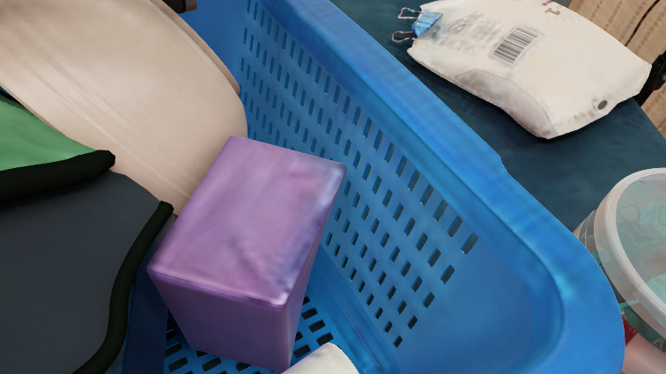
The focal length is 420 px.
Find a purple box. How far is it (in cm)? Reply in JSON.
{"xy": [247, 312], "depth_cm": 13.6}
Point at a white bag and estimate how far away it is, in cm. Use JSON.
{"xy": [516, 70], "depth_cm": 30.0}
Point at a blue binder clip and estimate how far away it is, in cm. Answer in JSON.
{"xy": [433, 17], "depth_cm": 34.3}
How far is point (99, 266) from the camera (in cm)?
11.4
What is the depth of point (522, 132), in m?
0.304
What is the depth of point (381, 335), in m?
0.188
